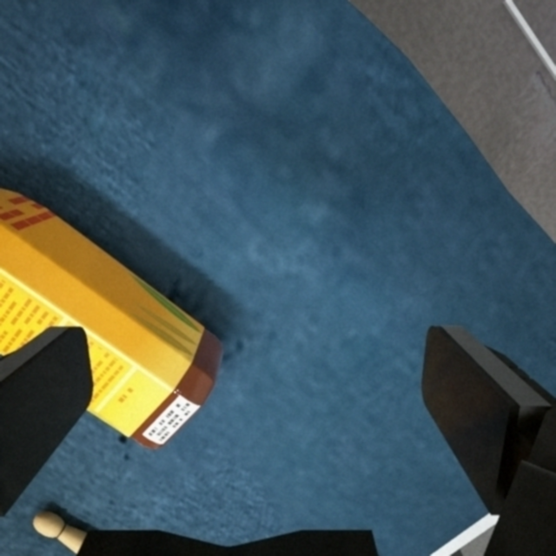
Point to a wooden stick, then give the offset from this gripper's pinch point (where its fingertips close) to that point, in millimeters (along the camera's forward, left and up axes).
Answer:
[51, 529], offset (192, 162, -167)

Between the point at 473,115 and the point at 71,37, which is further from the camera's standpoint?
the point at 473,115

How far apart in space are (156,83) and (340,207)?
11.9cm

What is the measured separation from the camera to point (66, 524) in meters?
0.32

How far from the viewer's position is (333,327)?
0.864 feet

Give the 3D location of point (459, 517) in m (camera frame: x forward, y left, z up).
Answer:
(0.320, -0.142, -0.187)

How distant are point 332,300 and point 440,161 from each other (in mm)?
102

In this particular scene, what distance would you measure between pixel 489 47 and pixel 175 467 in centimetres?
97.3

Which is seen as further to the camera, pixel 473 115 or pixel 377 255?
pixel 473 115

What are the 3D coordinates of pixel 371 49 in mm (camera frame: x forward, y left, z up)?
(210, -48, 118)

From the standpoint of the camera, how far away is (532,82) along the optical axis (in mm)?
871

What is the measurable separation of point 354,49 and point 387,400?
8.58 inches

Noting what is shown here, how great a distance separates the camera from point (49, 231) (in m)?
0.21

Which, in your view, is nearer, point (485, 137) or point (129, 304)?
point (129, 304)

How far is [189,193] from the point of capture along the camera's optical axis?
0.23 meters

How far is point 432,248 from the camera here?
0.808 ft

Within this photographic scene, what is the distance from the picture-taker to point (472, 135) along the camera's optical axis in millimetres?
906

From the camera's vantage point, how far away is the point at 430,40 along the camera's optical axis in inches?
33.19
